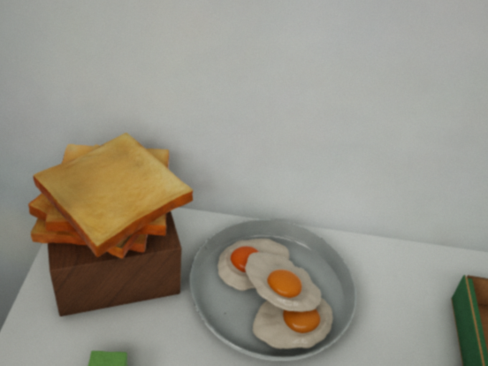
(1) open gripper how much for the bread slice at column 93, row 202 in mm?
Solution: 115 mm wide.
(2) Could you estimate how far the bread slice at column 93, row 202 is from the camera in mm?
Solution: About 551 mm.
